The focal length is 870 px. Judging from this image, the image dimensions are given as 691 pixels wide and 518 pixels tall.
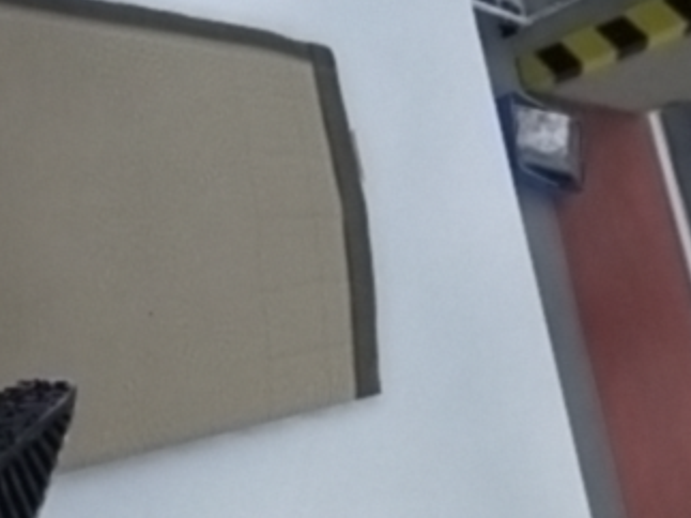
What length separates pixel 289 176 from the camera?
0.380 m

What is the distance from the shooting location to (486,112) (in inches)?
21.06

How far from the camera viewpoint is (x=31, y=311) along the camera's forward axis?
290 mm

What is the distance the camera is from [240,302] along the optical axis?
351 mm

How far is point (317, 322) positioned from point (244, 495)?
0.074 meters

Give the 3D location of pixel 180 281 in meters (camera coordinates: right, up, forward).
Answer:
(-0.060, -0.006, 0.332)

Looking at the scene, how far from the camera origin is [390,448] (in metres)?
0.410

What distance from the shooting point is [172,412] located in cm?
32.4

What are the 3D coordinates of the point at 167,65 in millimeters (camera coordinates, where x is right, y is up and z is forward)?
(-71, 79, 346)

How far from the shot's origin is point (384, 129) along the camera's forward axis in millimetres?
456

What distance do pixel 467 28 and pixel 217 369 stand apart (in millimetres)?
303

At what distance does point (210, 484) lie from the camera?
1.112ft

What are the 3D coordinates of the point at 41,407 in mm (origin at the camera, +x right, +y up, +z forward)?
(-55, -26, 172)

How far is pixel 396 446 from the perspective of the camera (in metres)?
0.414
